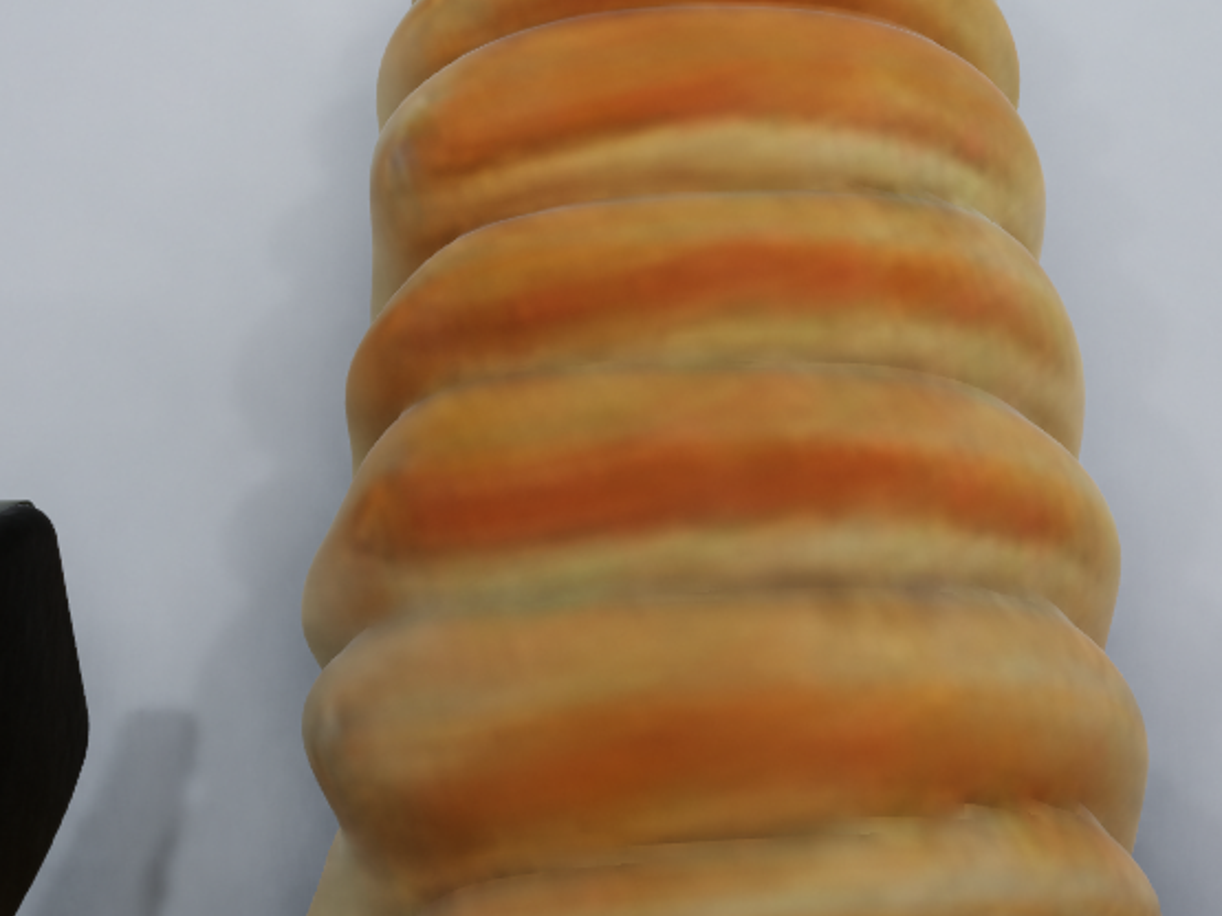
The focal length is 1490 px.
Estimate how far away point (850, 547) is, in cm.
10.1
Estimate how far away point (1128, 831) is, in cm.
10.9
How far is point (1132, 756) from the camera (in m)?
0.105
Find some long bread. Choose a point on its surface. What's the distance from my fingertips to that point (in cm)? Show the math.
Where the fingertips would meet: pixel (776, 607), depth: about 10.6 cm
Long bread: pixel (793, 505), depth: about 10.1 cm
Forward = object depth - fingertip depth = 10.1 - 10.6 = -0.5 cm
Right of the fingertips: about 0.1 cm
Down from the fingertips: about -0.8 cm
Distance = sqrt(forward^2 + right^2 + down^2) = sqrt((-0.5)^2 + 0.1^2 + (-0.8)^2) = 0.9 cm
